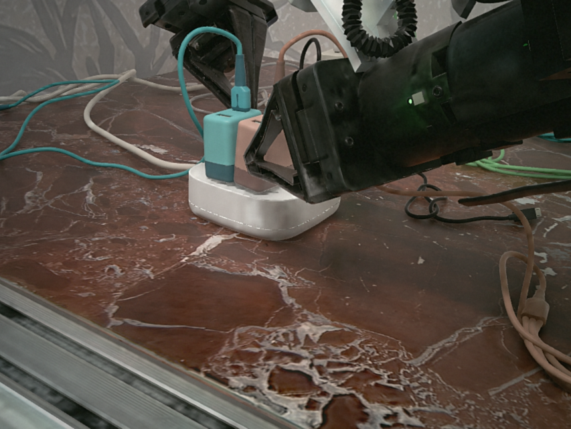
sensor-to-pinkish-beige usb cable located at (533, 320) distance: 356 mm
depth of the teal plug located at (221, 167): 448 mm
3D distance between the pinkish-beige usb cable located at (533, 320) and the black usb cable located at (436, 212): 147 mm
the white power strip cord located at (126, 145) depth: 595 mm
depth reading for the black usb cable located at (436, 212): 489 mm
